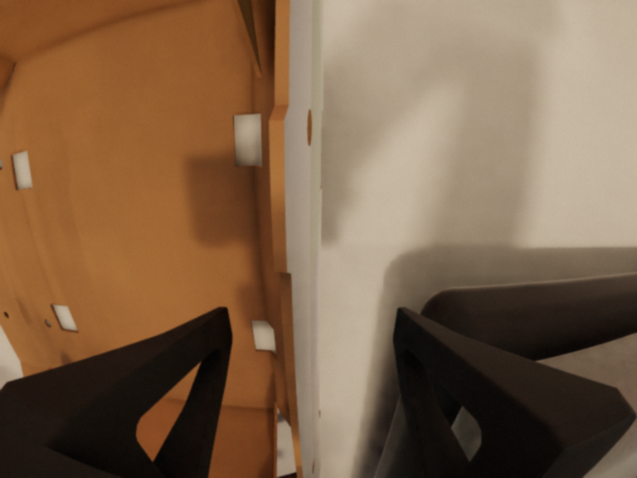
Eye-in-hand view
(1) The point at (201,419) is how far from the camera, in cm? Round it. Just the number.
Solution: 8
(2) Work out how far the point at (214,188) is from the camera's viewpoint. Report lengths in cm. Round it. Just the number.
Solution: 23
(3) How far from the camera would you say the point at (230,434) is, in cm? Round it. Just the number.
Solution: 30
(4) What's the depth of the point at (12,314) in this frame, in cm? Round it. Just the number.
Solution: 28
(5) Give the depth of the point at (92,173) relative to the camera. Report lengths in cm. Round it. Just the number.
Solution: 22
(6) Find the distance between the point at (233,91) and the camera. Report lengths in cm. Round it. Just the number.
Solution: 20
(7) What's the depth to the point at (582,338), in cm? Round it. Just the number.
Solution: 15
